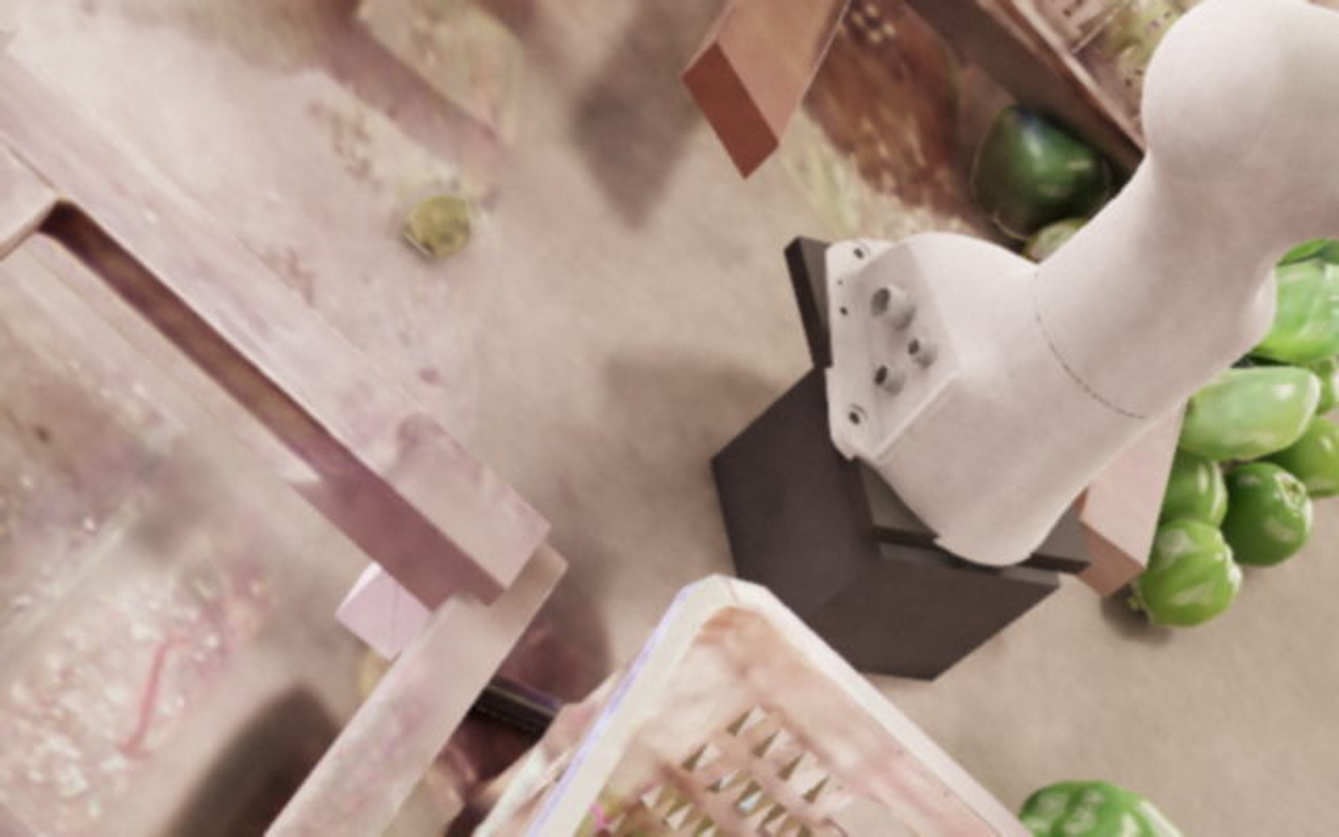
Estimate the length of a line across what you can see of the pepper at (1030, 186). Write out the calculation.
Physical size ≈ 8.1 cm
Endpoints: (1004, 229), (1064, 135)
Size in the image = √((1064 - 1004)² + (229 - 135)²) = 112 px
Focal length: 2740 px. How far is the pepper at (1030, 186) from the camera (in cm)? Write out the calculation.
Depth = focal length · physical size / size in the image = 2740 · 8.1 / 112 = 198.2 cm
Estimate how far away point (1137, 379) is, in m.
1.484
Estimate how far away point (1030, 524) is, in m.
1.581
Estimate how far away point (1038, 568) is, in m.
1.636
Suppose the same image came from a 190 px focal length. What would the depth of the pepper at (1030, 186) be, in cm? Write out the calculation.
Depth = focal length · physical size / size in the image = 190 · 8.1 / 112 = 13.7 cm
